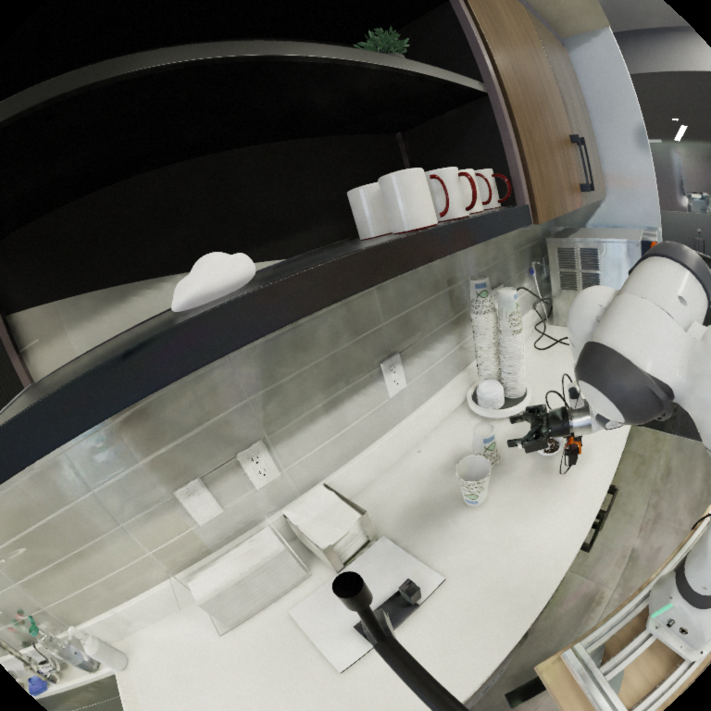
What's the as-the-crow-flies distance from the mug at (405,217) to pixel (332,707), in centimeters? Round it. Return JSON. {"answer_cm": 87}
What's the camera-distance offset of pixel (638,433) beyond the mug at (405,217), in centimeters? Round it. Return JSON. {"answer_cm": 107}
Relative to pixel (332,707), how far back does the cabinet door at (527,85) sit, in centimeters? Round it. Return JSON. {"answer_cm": 22}
